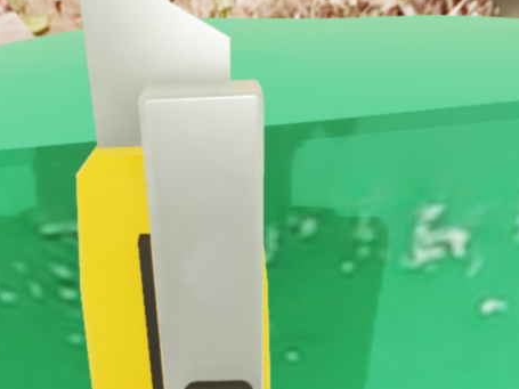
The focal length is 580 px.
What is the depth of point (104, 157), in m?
0.074
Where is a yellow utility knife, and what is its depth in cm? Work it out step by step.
Location: (162, 221)
Edge pixels: (80, 271), (265, 266)
Span in pixels = sqrt((265 - 80)^2 + (271 - 266)^2) = 185 px
Real span: about 2.5 cm
Distance = focal length * real span / span in pixels = 580 * 2.5 / 185 = 7.8 cm
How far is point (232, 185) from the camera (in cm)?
7.1
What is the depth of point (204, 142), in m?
0.069
